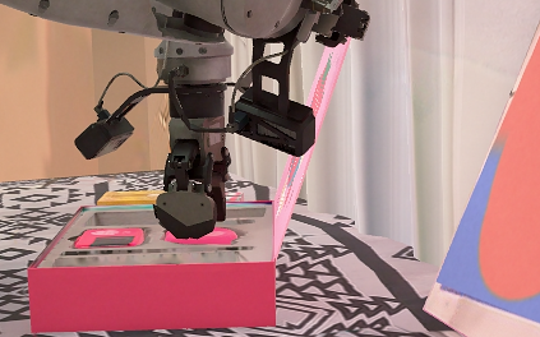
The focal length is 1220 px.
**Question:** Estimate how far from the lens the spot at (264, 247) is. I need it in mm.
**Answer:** 1212 millimeters

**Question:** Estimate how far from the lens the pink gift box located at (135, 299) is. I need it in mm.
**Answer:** 1129 millimeters

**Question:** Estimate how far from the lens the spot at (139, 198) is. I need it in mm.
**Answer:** 1695 millimeters

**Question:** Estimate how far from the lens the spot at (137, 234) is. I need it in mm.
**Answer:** 1279 millimeters

